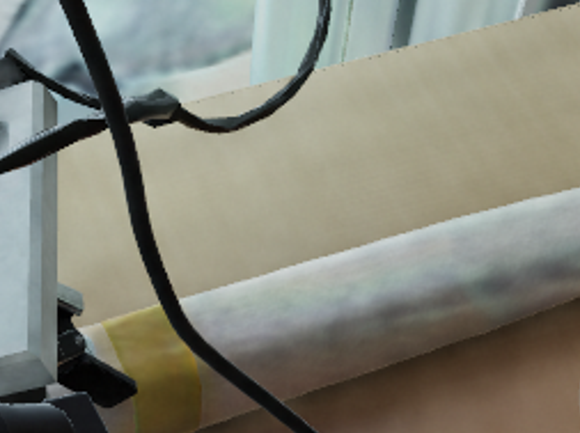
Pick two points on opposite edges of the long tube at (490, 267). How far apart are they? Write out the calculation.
Physical size ≈ 7.1 cm
Edges: (474, 213), (507, 322)
Size in the image = √((507 − 474)² + (322 − 213)²) = 114 px
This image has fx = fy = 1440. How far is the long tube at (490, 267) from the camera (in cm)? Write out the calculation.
Depth = focal length × physical size ÷ size in the image = 1440 × 7.1 ÷ 114 = 89.7 cm
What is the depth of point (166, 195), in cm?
94.7
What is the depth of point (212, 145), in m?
0.979
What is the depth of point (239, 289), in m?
0.833
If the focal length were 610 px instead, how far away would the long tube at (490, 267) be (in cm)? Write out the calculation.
Depth = focal length × physical size ÷ size in the image = 610 × 7.1 ÷ 114 = 38.0 cm
